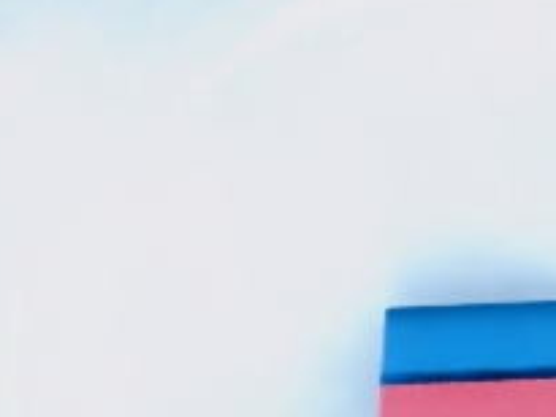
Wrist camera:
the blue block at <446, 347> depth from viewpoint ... 7.2 in.
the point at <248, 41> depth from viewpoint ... 7.5 in.
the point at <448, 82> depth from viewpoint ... 7.5 in.
